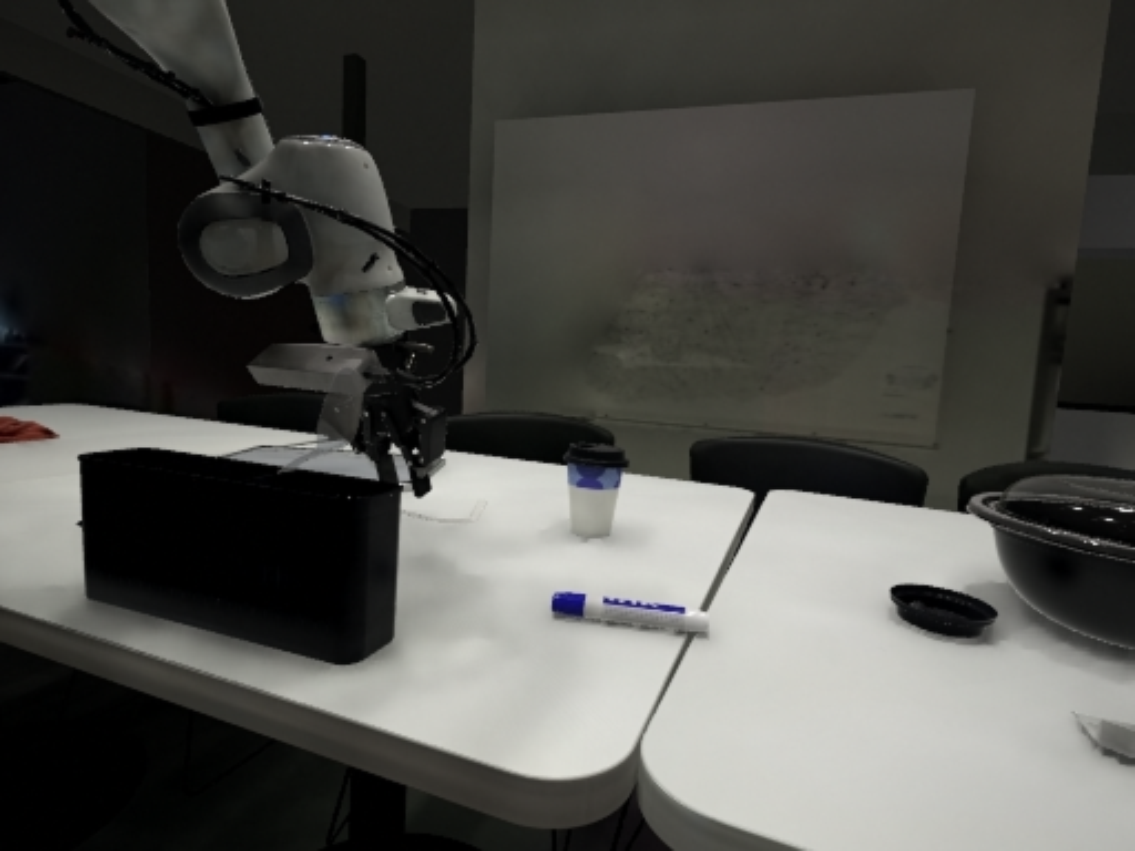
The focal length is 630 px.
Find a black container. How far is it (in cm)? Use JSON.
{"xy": [256, 581], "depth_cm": 42.0}
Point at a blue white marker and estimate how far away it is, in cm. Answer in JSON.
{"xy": [604, 608], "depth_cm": 50.0}
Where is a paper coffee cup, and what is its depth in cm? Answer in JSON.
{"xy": [599, 510], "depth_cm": 74.2}
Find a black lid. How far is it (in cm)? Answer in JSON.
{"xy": [945, 608], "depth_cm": 58.1}
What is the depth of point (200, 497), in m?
0.430
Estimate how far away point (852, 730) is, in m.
0.376
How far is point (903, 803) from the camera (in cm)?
31.4
